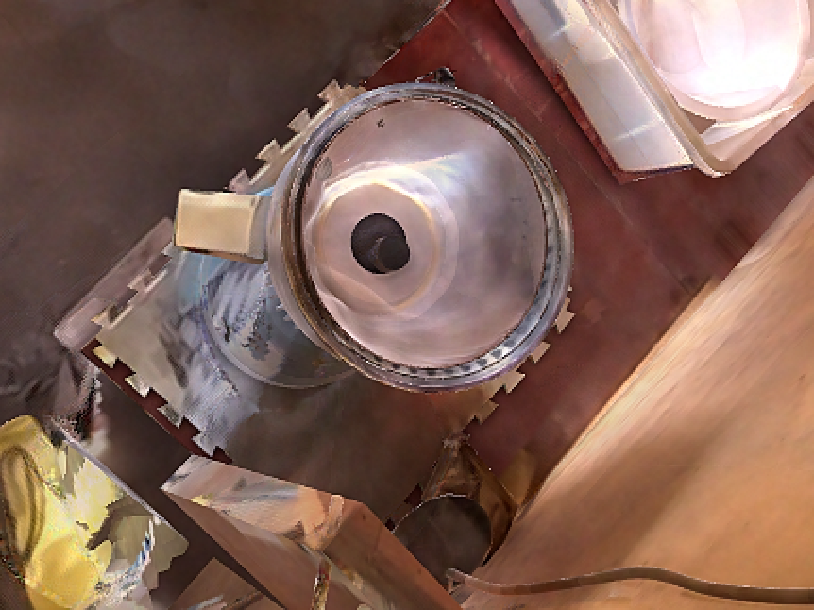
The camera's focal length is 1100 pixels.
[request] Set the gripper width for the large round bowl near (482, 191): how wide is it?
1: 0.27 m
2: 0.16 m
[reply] 1: 0.27 m
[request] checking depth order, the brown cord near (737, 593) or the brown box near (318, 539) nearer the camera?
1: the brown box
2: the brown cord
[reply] 2: the brown cord
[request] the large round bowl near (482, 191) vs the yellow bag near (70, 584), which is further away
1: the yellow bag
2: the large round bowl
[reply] 1: the yellow bag
